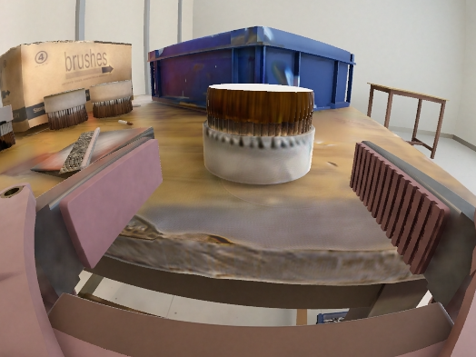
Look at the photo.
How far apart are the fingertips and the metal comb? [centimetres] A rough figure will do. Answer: 17 centimetres in a straight line.
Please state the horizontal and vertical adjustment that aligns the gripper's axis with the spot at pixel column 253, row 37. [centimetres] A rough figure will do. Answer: It needs 1 centimetre left and 8 centimetres up.
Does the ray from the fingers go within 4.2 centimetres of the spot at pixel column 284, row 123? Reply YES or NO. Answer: YES
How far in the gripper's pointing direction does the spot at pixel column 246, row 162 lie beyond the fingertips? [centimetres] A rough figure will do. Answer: 3 centimetres ahead.
